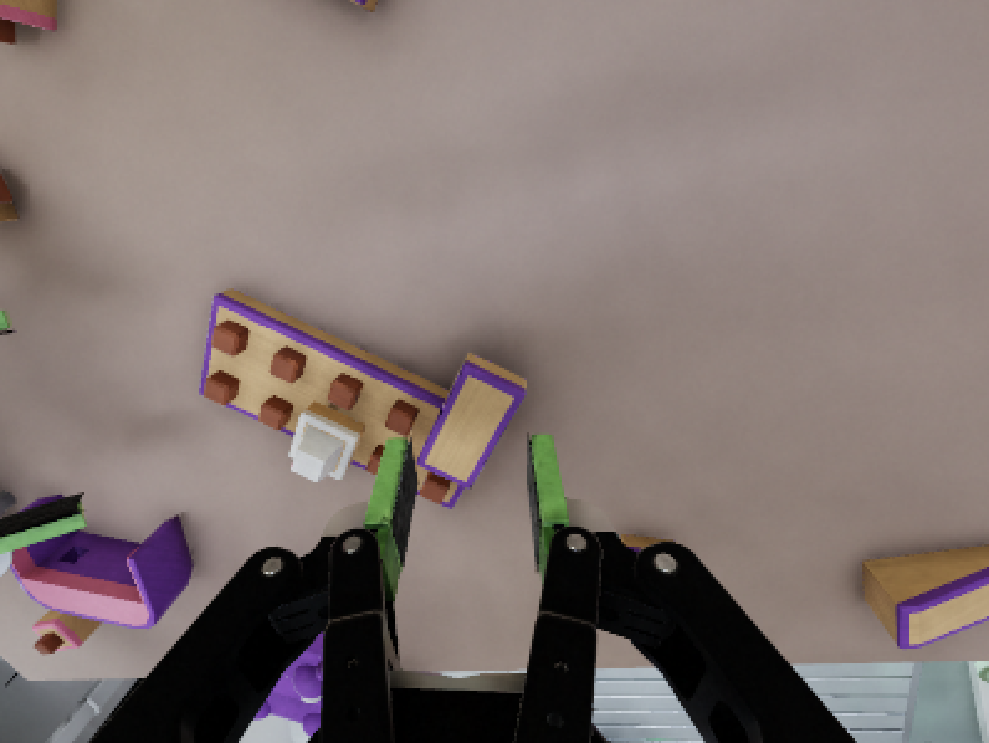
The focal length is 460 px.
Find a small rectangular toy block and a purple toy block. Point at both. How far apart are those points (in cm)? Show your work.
Small rectangular toy block: at (478, 398), depth ≈ 21.4 cm
Purple toy block: at (110, 565), depth ≈ 34.1 cm
Gap in the image plane ≈ 29.2 cm
Depth gap = 34.1 - 21.4 = 12.7 cm
Total distance = √(gap in the image plane² + depth gap²) = √(29.2² + 12.7²) = 31.8 cm
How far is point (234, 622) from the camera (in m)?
0.099
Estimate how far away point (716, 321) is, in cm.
21.0
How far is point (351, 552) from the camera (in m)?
0.111
